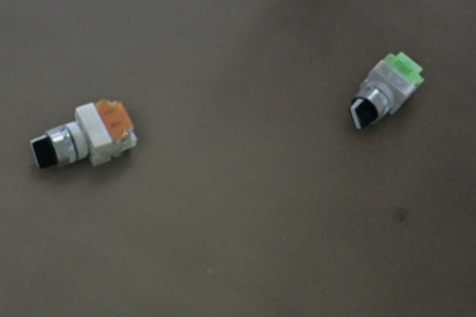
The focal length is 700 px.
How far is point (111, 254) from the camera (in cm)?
50.4
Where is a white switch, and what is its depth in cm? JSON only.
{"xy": [388, 96], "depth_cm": 57.7}
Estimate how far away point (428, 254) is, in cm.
54.9
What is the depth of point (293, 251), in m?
0.529
